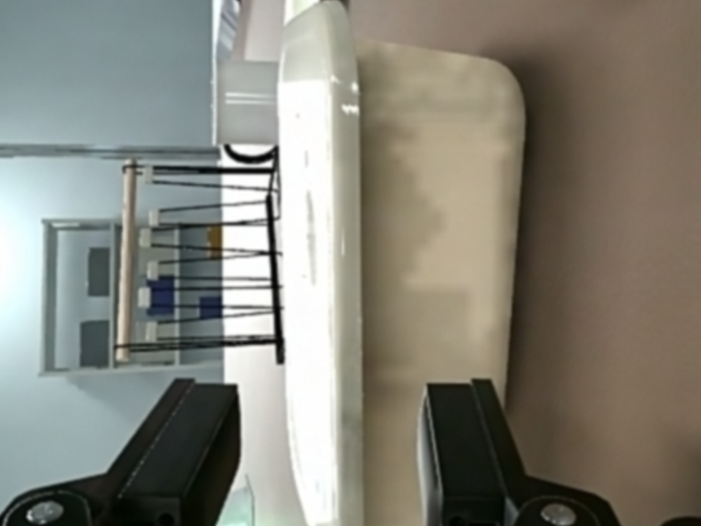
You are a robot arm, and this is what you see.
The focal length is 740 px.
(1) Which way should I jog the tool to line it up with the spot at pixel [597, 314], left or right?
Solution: Right
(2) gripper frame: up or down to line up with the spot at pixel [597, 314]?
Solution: Up
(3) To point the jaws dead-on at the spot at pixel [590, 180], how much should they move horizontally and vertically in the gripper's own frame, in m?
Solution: Right 0.070 meters, then up 0.049 meters
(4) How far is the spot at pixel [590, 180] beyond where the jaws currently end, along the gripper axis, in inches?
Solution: 1.9 inches
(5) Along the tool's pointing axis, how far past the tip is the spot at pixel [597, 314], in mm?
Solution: 37 millimeters
